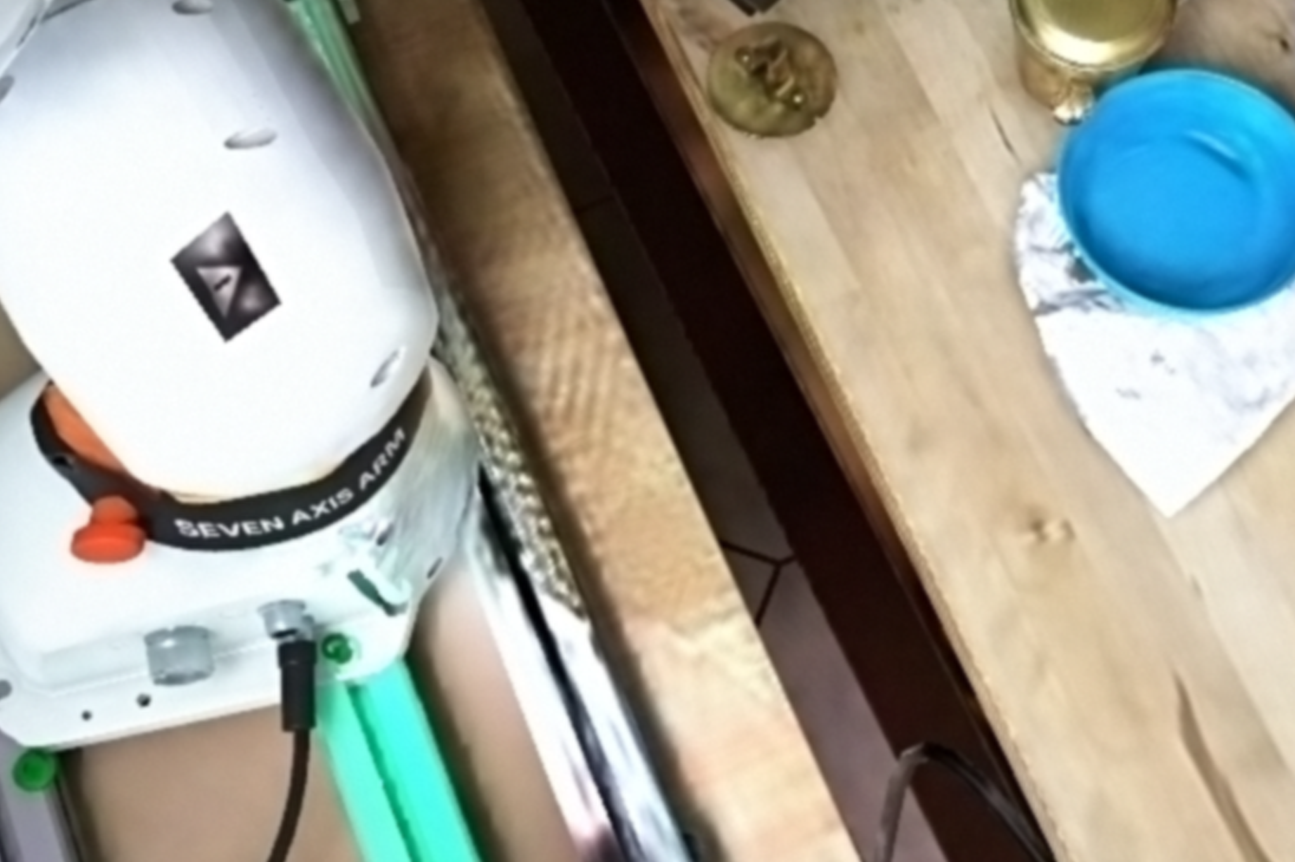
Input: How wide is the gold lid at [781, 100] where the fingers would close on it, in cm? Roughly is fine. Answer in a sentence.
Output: I'd say 6 cm.
